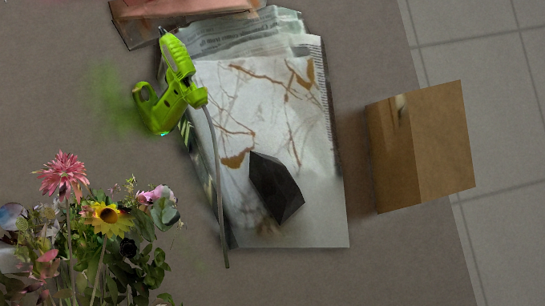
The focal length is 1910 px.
Query: i need the depth for the brown box at [399, 150]
Give it in m. A rough figure will do.
Result: Somewhere near 3.5m.
Query: i need the depth for point [336, 99]
Give it in m. A rough figure will do.
Result: Somewhere near 3.6m.
Query: i need the depth for the green glue gun at [164, 110]
Give it in m. A rough figure will do.
Result: Somewhere near 3.2m.
